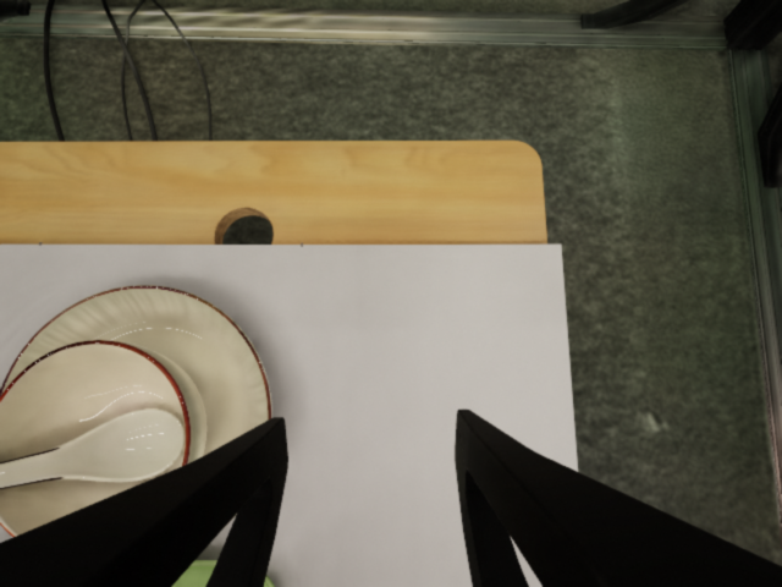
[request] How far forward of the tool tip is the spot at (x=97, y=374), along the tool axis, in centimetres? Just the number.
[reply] 17
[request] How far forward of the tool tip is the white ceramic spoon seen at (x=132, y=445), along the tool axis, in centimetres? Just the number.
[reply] 15
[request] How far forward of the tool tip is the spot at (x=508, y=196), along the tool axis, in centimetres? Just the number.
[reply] 29
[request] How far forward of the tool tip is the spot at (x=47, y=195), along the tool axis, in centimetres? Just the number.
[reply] 29
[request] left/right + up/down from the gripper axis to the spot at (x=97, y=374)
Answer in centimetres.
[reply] left 19, down 8
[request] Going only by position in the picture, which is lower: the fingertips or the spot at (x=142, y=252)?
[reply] the fingertips
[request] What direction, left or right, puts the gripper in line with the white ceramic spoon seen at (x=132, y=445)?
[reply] left
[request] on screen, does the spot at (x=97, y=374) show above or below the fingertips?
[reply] above
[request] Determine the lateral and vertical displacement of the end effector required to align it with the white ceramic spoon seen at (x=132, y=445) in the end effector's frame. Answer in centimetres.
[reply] left 16, down 12
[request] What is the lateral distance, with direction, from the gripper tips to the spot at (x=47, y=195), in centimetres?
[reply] left 28
